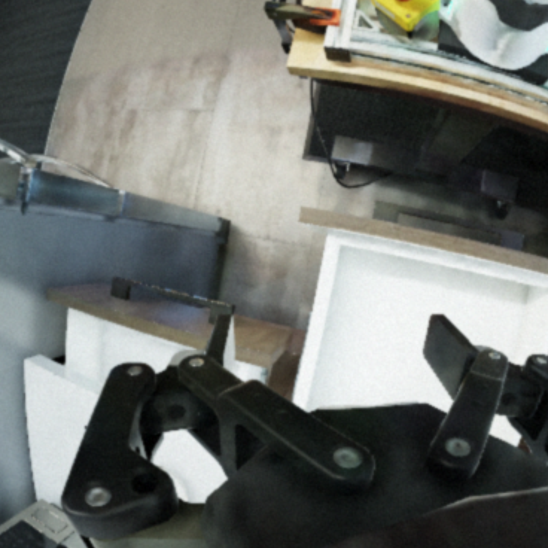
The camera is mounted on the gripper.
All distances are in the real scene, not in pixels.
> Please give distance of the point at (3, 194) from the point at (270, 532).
About 557 millimeters, straight-line.
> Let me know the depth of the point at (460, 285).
About 485 millimeters from the camera.
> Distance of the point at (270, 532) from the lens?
Somewhere near 57 millimeters.
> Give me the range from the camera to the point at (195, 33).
Roughly 1324 millimeters.
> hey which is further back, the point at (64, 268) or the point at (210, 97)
The farther one is the point at (210, 97).
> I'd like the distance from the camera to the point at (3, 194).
Its depth is about 425 millimeters.
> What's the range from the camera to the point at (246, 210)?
That's 1301 millimeters.
